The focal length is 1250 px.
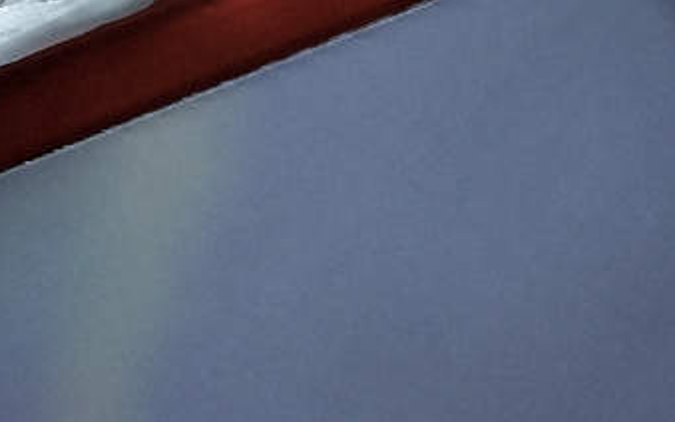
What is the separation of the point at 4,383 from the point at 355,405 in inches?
7.23

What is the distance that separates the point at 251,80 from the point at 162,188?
0.069 m

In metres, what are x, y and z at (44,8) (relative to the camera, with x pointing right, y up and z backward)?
(-0.130, 0.090, -0.574)

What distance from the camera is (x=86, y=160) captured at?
2.000ft

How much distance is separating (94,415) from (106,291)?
0.070m

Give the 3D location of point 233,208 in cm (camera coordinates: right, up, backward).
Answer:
(-5.1, 0.1, -63.3)

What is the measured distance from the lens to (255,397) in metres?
0.672

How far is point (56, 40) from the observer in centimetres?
58.9

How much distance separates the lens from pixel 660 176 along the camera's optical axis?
67.8cm

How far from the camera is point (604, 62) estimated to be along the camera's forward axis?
2.126 ft

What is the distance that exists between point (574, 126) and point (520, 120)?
0.031 metres

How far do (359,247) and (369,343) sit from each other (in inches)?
2.22

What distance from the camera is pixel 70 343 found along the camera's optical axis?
640mm

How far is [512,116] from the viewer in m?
0.648

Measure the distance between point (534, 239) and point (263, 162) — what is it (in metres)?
0.156

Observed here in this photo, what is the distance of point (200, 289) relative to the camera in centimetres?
64.4

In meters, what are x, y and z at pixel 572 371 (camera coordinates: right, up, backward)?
(0.135, -0.092, -0.709)

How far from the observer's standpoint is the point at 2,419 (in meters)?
0.646
